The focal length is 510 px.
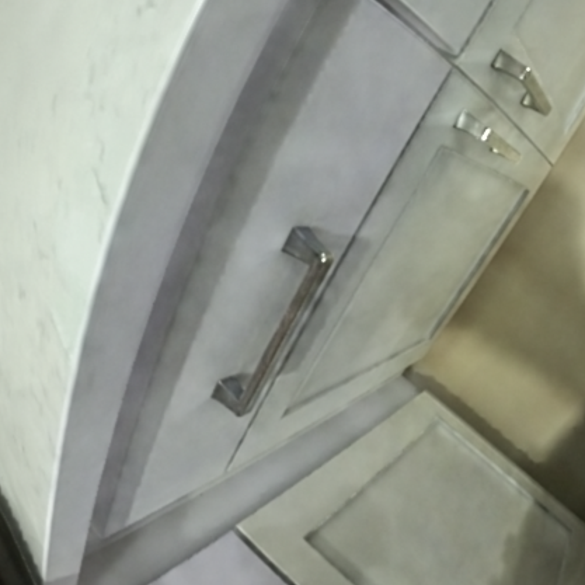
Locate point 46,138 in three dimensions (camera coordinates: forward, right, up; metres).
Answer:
(0.207, -0.111, 0.071)

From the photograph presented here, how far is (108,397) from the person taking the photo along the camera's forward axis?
244mm

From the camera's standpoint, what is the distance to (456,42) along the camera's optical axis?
0.311 metres

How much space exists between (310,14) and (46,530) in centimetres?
32.2

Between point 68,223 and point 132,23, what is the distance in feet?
0.279

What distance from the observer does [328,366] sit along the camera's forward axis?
58.1 centimetres

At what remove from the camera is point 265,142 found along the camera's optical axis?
0.814ft

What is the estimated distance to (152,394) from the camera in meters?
0.313

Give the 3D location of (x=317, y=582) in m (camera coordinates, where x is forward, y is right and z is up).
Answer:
(0.490, 0.022, -0.313)

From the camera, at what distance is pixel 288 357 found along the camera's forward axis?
45.0 cm

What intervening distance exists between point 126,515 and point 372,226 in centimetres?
31.7

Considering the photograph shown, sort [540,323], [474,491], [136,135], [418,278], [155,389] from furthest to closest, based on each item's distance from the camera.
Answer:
1. [540,323]
2. [474,491]
3. [418,278]
4. [155,389]
5. [136,135]

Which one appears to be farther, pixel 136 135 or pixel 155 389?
pixel 155 389

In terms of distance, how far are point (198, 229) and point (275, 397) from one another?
26.2 cm

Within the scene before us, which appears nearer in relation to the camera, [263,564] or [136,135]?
[136,135]

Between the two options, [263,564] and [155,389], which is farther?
[263,564]

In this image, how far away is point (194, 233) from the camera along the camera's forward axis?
0.267 metres

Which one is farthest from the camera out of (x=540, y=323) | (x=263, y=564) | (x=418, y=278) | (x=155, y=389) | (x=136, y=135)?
(x=540, y=323)

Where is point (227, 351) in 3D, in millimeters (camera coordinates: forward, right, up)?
(356, -46, -41)

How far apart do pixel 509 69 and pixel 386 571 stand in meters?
0.560

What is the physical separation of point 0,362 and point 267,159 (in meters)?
0.191

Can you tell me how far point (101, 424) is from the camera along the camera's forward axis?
0.252 metres

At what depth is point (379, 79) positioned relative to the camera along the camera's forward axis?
0.919ft
